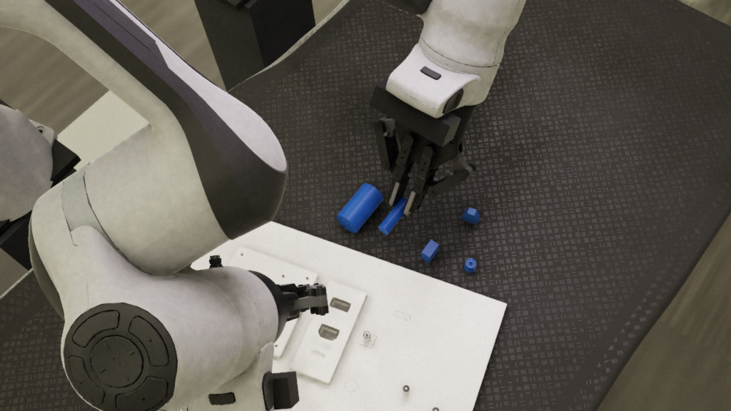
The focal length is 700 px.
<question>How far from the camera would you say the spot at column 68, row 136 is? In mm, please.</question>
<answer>It's about 1625 millimeters away.</answer>
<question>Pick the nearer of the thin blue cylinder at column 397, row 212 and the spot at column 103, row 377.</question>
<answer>The nearer one is the spot at column 103, row 377.</answer>
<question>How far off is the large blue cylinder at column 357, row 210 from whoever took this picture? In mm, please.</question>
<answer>877 millimeters or so.</answer>
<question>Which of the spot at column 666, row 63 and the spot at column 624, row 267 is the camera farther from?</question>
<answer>The spot at column 666, row 63 sits farther back.</answer>
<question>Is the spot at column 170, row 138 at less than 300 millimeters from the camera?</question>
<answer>no</answer>
